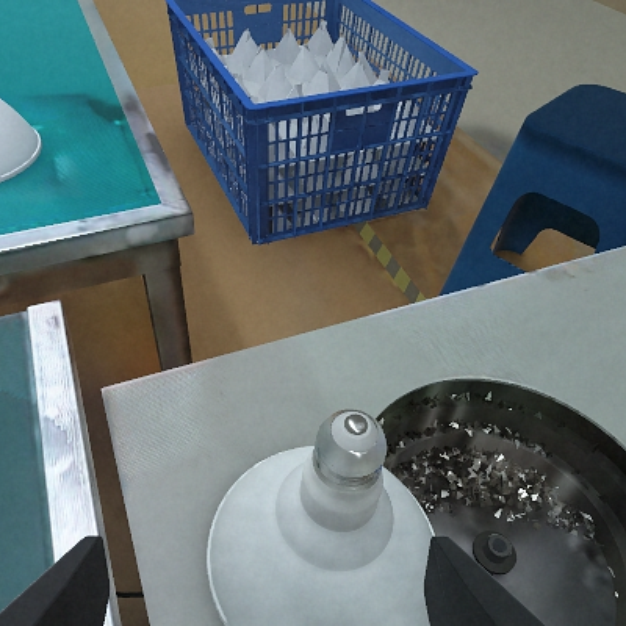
In image space, the end effector points at the point at (565,586) after moving down.
In the gripper's forward direction, the gap from the tips to the point at (565,586) measures 17.7 cm.
Compared with the fingertips, the point at (565,586) sits off to the side by 18.9 cm right.
